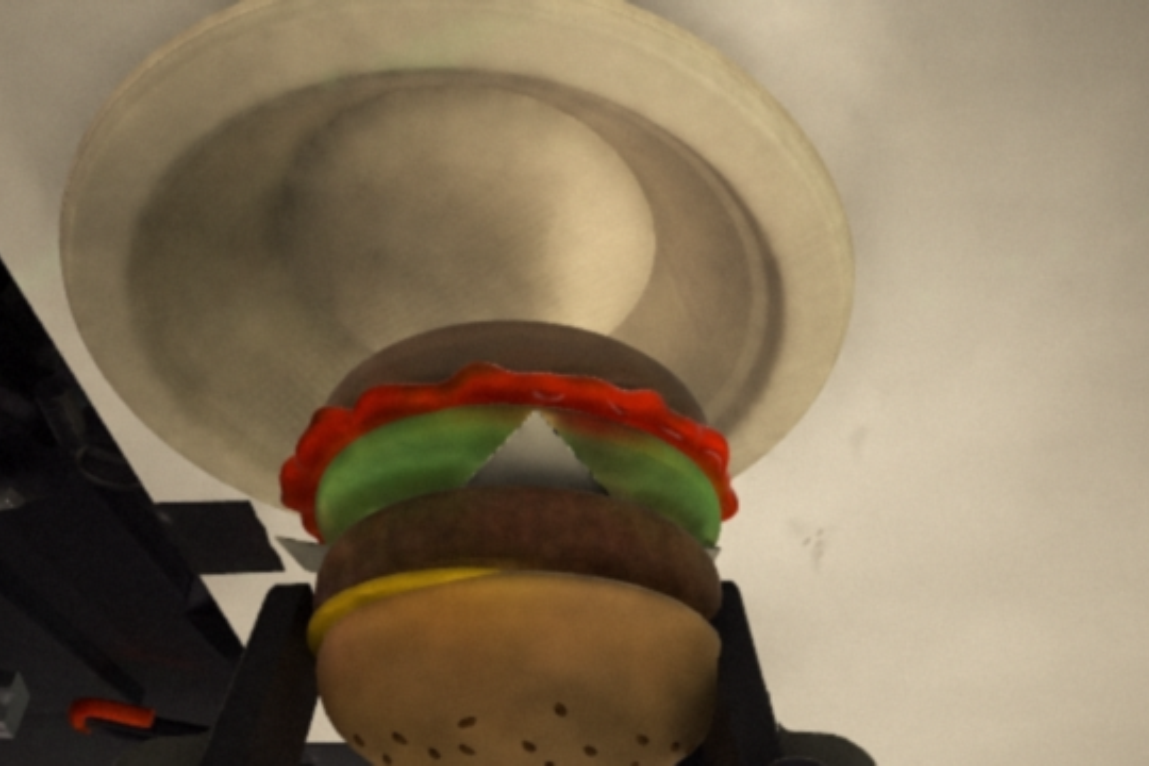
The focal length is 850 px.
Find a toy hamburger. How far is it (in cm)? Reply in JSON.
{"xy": [454, 492], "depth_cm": 12.1}
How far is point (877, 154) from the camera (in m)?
0.185
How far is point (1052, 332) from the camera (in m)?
0.227
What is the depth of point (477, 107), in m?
0.174
